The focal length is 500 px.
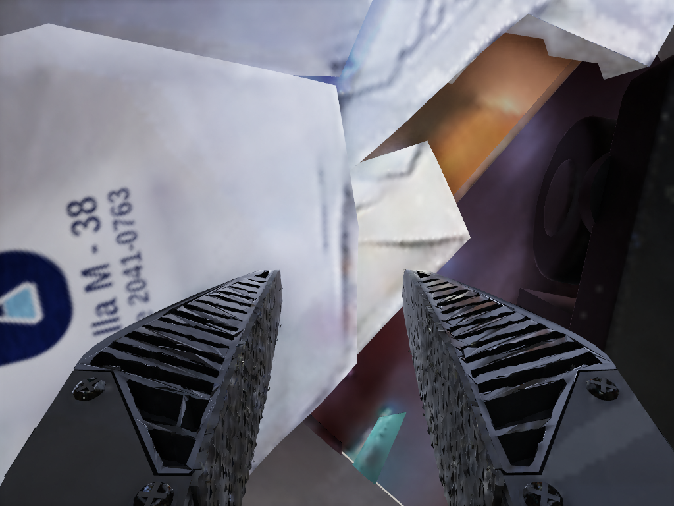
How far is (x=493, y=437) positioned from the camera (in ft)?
0.225

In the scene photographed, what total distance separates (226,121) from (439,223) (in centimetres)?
9.7

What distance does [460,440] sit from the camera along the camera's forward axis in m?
0.079

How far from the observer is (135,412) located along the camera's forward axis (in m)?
0.073

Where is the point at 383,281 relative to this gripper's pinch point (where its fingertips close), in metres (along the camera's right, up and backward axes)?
(0.018, -0.004, -0.077)

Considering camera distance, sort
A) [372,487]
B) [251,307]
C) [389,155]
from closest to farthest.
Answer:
[251,307]
[389,155]
[372,487]

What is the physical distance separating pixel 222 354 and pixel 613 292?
1.105 ft

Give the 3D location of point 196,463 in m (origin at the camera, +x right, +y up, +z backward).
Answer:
(-0.018, -0.027, -0.065)

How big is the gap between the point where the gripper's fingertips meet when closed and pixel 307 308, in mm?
35

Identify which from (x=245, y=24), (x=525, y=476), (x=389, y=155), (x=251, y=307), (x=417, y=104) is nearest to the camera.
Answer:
(x=525, y=476)

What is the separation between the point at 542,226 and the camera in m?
0.559

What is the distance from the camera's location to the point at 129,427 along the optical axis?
2.76 inches

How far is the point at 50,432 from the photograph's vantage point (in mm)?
69

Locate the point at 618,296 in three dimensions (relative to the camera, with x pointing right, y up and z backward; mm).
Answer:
(193, -30, -341)

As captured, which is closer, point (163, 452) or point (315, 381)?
point (163, 452)

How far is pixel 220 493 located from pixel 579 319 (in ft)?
1.259

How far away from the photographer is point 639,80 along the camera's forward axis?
0.375 meters

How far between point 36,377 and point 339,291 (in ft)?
0.350

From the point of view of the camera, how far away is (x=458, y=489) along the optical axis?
0.080 metres

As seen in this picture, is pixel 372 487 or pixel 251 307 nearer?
pixel 251 307

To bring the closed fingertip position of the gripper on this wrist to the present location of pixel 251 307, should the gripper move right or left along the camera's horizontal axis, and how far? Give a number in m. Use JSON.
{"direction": "left", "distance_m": 0.019}

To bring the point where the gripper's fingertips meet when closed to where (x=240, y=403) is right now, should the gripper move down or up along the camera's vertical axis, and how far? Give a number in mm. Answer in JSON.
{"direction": "down", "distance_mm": 18}

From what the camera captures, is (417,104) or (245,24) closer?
(245,24)

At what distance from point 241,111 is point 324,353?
8.1 centimetres

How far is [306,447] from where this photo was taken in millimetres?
607

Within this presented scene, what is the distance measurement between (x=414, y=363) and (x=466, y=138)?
0.458 ft

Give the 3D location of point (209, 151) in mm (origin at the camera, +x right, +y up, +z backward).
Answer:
(-39, 31, -154)
